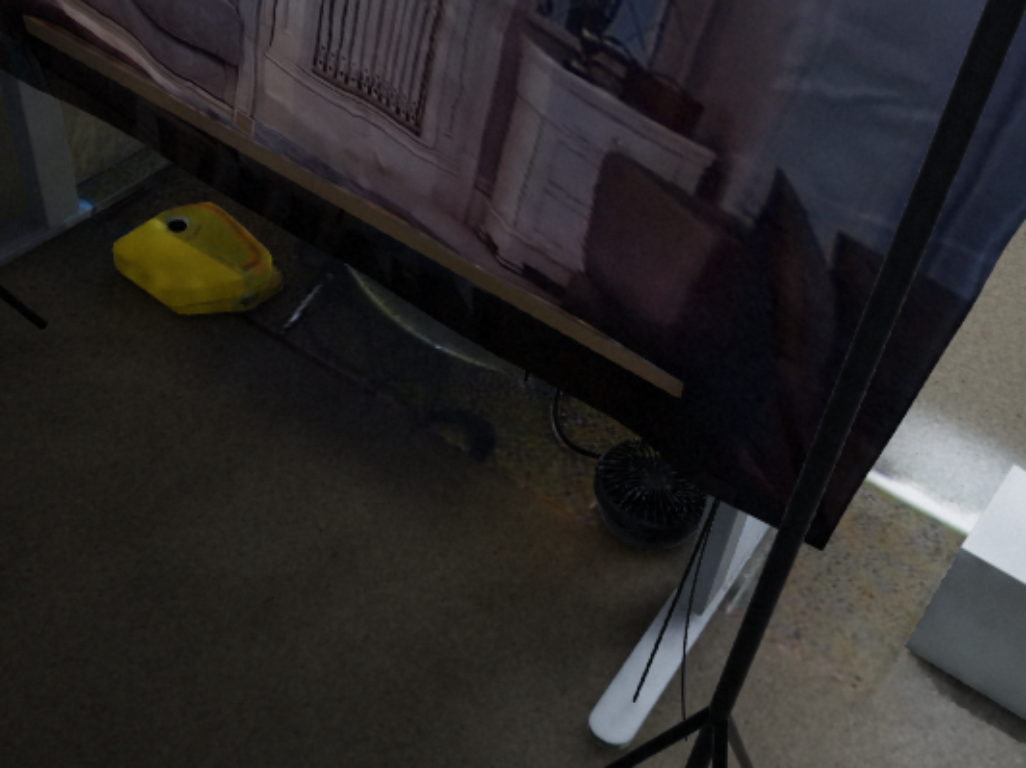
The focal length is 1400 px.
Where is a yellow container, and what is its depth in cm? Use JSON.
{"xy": [201, 268], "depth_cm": 253.5}
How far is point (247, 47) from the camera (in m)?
1.500
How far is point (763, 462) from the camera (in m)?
1.437
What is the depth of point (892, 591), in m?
2.351
